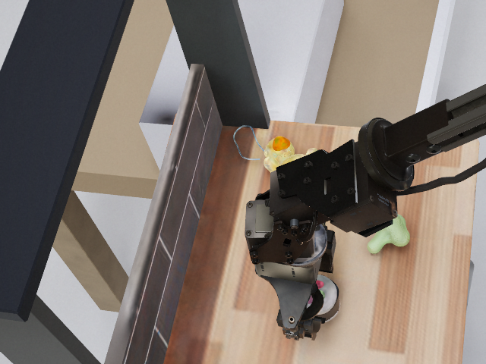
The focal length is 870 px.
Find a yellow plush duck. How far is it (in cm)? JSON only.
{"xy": [280, 149], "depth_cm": 80.9}
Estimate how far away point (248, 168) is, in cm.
84.0
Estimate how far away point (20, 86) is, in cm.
46.8
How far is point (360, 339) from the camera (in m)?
0.737
